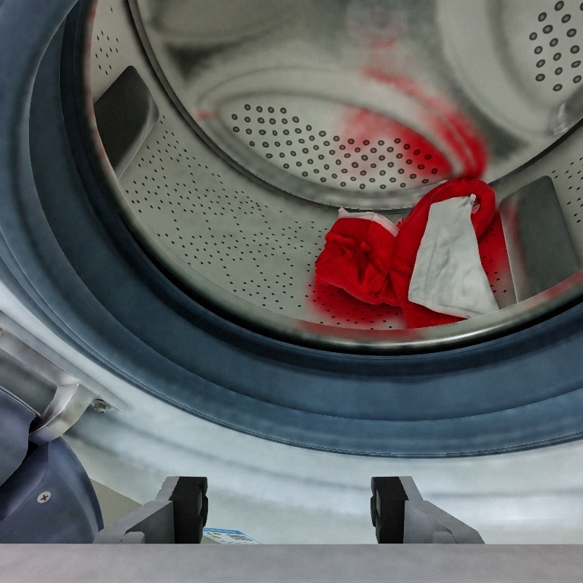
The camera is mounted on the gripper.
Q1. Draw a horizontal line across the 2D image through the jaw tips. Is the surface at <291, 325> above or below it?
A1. In the 2D image, the surface at <291, 325> is above the jaw tips.

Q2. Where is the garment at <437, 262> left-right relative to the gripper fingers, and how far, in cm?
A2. Best guess: 14.9 cm to the right.

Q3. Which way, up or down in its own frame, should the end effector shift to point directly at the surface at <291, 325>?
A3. Go up.

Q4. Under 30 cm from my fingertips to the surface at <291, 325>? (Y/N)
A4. Y

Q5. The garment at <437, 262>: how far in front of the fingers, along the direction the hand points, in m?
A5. 0.294 m.

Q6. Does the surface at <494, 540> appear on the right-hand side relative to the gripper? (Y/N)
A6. Y

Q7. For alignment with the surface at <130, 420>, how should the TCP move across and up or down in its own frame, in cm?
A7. It's 12.0 cm to the left and 4.5 cm down.

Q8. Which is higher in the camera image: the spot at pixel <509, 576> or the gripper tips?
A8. In the camera image, the gripper tips appear higher than the spot at pixel <509, 576>.

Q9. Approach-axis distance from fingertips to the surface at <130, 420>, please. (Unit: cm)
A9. About 15.8 cm, forward only.

